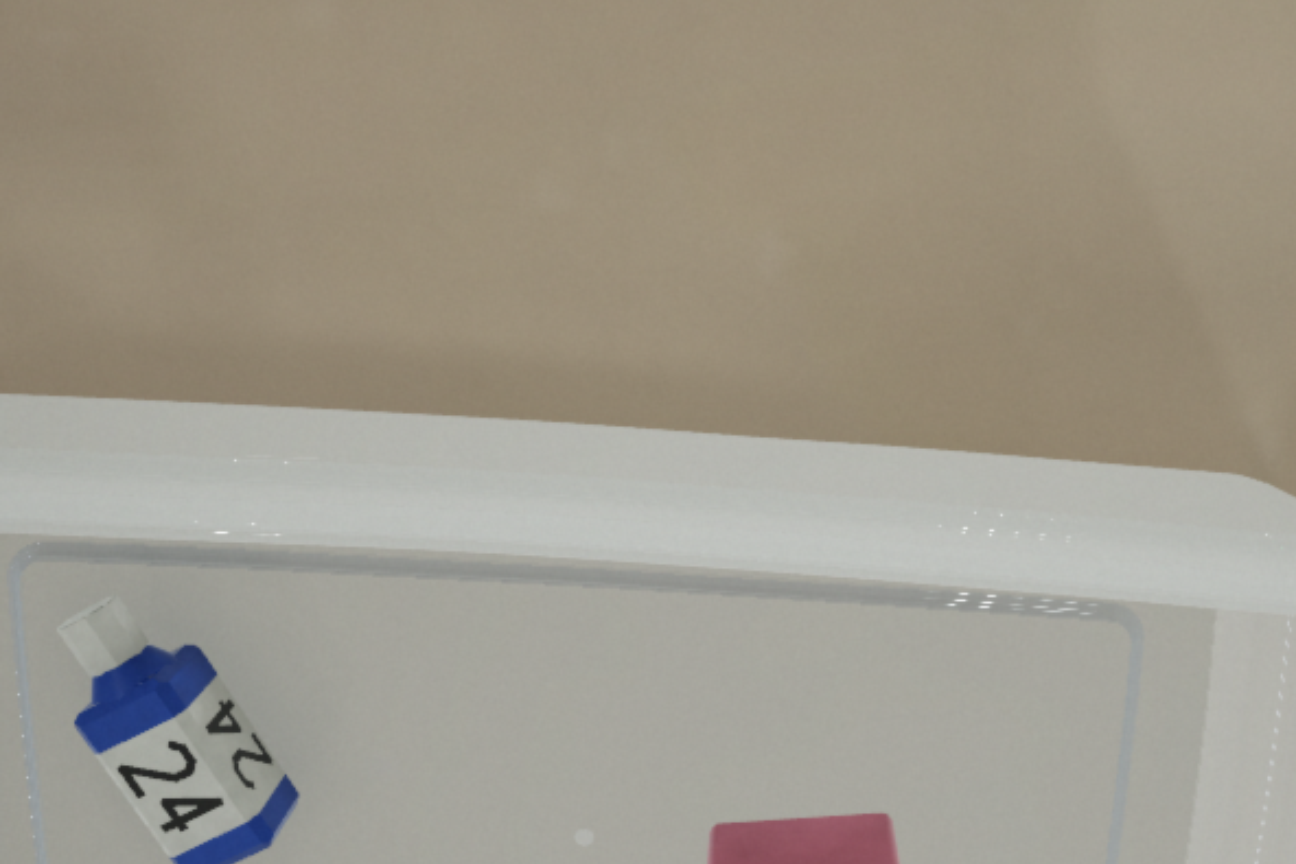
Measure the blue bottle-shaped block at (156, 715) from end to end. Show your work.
True span: about 5.4 cm
Opposite edges: (85, 610), (251, 855)
Span in pixels = sqrt((251 - 85)^2 + (855 - 610)^2) = 296 px
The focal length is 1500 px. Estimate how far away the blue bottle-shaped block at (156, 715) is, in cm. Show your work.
Distance from the camera = focal length * true span / span in pixels = 1500 * 5.4 / 296 = 27.4 cm
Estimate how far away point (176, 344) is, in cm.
27.8
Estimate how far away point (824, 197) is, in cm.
27.5
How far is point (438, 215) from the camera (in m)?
0.27
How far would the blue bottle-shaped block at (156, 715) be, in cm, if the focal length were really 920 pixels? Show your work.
Distance from the camera = focal length * true span / span in pixels = 920 * 5.4 / 296 = 16.8 cm
